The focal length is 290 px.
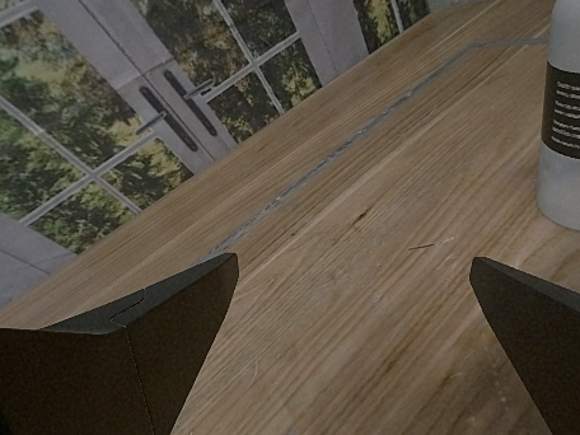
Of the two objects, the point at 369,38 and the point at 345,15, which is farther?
the point at 369,38

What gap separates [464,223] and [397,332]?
0.107 meters

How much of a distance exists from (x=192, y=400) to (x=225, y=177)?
1.121ft

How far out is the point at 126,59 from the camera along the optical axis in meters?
0.475

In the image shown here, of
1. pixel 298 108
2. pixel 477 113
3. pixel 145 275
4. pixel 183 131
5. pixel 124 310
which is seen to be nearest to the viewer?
pixel 124 310

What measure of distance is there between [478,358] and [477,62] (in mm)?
431

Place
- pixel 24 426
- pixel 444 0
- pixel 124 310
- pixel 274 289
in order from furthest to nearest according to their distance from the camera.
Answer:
pixel 444 0
pixel 274 289
pixel 124 310
pixel 24 426

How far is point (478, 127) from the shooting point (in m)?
0.292

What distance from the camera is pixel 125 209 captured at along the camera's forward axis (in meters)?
0.564

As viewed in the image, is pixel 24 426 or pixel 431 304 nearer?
pixel 24 426

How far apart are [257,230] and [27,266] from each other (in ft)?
1.387

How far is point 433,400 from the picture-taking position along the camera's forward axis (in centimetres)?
15.7

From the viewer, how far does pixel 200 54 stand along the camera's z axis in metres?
0.515

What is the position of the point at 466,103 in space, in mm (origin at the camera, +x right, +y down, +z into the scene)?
(227, -146, 334)

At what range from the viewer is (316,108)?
1.801 ft

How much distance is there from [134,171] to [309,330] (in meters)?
0.453

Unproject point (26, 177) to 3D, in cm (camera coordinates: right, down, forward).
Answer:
(-37.8, -6.1, 48.6)

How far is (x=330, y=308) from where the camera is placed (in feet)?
0.760

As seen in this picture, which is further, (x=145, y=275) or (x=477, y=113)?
(x=145, y=275)

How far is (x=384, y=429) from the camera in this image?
0.527 feet

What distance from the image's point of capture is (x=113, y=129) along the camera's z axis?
50.6cm

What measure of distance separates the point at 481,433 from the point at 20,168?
2.017 feet

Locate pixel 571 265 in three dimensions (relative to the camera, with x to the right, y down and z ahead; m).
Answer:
(0.182, 0.031, 0.162)
